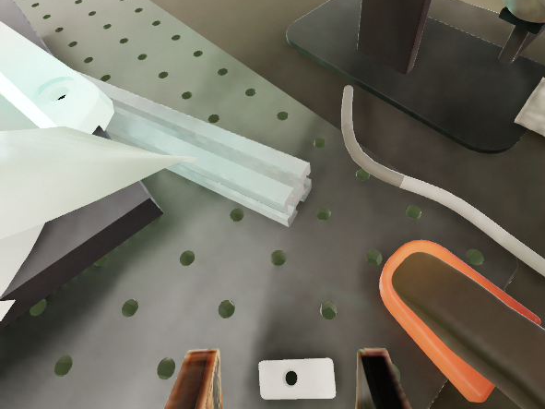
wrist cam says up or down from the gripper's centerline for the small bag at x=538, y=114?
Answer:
up
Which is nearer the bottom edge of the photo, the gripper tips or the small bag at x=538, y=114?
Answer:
the gripper tips
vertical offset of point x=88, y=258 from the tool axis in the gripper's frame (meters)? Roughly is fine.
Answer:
0.02 meters up
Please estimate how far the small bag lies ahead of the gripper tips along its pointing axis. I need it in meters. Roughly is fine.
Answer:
~0.09 meters
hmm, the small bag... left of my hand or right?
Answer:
right
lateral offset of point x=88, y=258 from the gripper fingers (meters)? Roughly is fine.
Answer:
0.06 meters to the left
